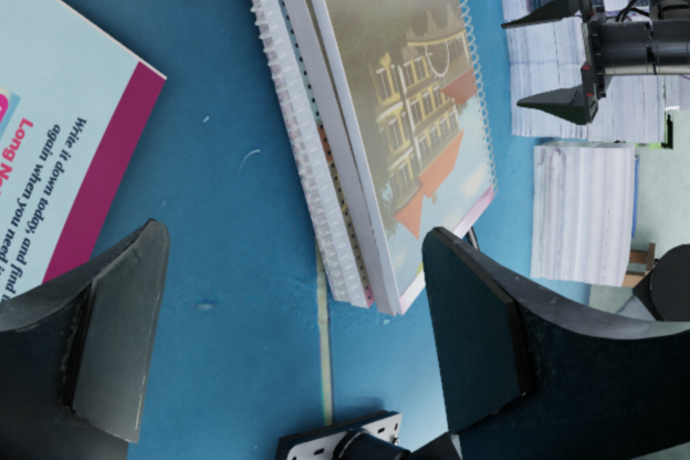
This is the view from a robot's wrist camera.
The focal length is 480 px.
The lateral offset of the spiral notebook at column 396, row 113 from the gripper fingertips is 0.080 m right.
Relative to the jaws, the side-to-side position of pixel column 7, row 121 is 0.144 m left.
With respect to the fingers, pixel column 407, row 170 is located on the right.
